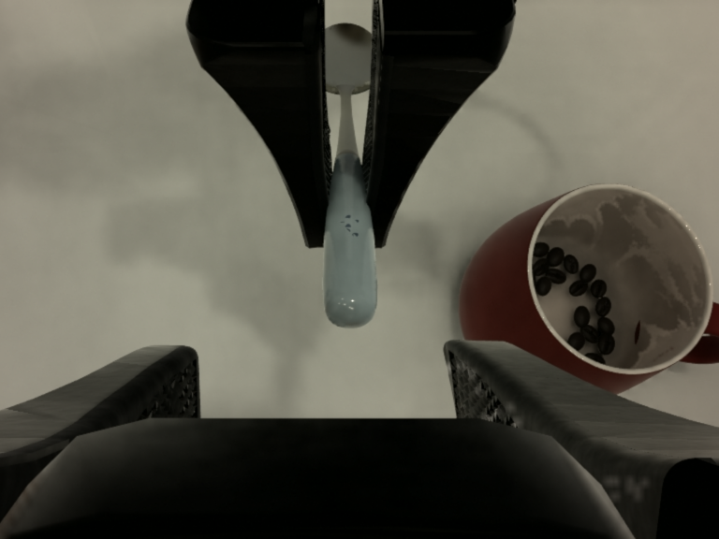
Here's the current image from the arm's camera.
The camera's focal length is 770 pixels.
Question: distance from the coffee beans at (575,342) to the spoon at (343,302)? In millimeters, please.
Answer: 253 millimetres

Question: With the spoon at (343,302) as zero, what's the depth of the point at (535,103)? In millimeters, please.
Answer: 274 millimetres

Question: From where this photo was taken, how far away is the point at (555,256)? In millimeters, please.
Answer: 388 millimetres

Question: depth of the coffee beans at (575,342)
In millimeters, please.
Answer: 378 millimetres

Question: When you look at this picture and think about how far things are from the camera, which would you say is nearer, the point at (644,169) or the point at (10,276)?
Answer: the point at (10,276)

Question: In terms of distance from the camera, does the point at (634,377) exceed the point at (175,12)?
Answer: nope

